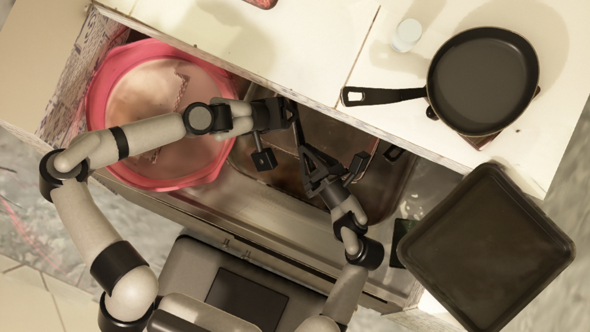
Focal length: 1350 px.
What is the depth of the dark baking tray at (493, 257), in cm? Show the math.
True span ≈ 25.6 cm
Edge pixels: (435, 299), (535, 203)
Span in pixels = sqrt((535 - 435)^2 + (299 - 203)^2) = 139 px
Distance = focal length * true span / span in pixels = 1350 * 25.6 / 139 = 248.6 cm
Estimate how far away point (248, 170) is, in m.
3.059
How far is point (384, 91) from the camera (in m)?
2.448
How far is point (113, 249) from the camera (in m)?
2.339
